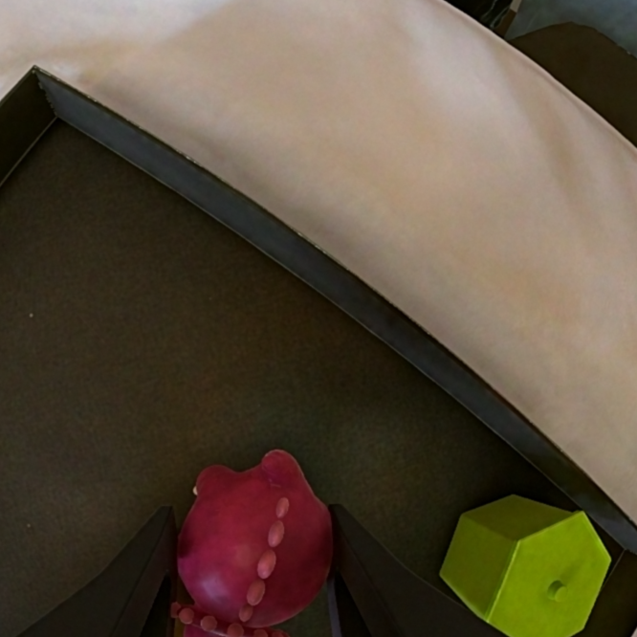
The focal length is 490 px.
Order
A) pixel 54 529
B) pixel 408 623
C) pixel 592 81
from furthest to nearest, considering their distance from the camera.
pixel 592 81
pixel 54 529
pixel 408 623

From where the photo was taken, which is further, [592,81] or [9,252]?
[592,81]

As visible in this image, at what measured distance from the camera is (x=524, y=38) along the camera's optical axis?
458 mm

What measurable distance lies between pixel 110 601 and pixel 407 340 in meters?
0.122

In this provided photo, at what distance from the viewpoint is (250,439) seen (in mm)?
161

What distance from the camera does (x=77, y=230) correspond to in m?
0.156

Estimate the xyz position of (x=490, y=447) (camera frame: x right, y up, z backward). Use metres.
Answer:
(0.069, -0.049, -0.182)

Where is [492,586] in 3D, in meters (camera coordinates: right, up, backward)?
(0.060, -0.085, -0.137)

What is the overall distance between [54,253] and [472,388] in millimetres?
150

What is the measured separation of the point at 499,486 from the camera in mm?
181

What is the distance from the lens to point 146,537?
0.265ft

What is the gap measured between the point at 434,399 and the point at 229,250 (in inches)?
3.63

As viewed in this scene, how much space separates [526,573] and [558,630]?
34 millimetres

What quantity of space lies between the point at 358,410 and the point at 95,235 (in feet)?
0.365

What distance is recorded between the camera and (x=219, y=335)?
0.163m

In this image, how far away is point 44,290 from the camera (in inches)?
5.94

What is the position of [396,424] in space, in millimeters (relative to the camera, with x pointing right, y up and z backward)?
(29, -38, -174)

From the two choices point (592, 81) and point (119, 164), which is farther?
point (592, 81)

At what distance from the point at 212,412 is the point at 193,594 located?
0.079 meters

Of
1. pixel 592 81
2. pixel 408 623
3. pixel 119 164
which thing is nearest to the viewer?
pixel 408 623

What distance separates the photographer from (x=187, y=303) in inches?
6.37

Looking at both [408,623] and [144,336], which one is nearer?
[408,623]

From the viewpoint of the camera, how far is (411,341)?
15.8cm
